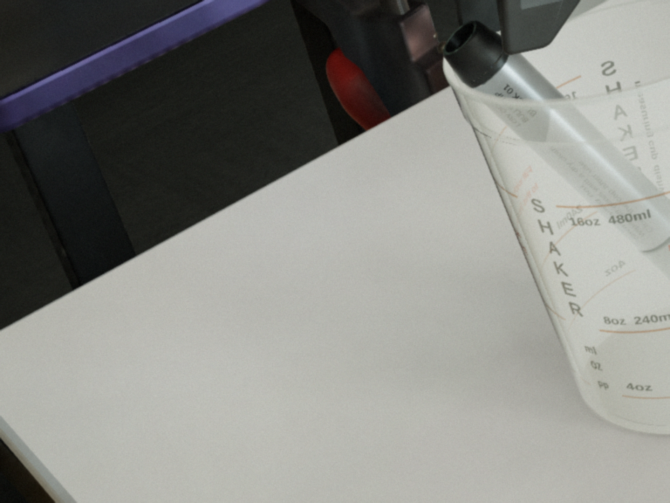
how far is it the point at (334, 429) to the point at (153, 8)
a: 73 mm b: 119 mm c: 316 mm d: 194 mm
c
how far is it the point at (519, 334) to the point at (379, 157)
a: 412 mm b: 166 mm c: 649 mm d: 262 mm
b
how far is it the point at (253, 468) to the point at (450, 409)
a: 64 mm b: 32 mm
a
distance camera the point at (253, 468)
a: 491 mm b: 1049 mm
a
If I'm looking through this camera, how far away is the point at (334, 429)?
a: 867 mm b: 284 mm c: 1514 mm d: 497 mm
d
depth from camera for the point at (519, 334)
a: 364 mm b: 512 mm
b
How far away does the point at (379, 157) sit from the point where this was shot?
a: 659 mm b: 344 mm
a
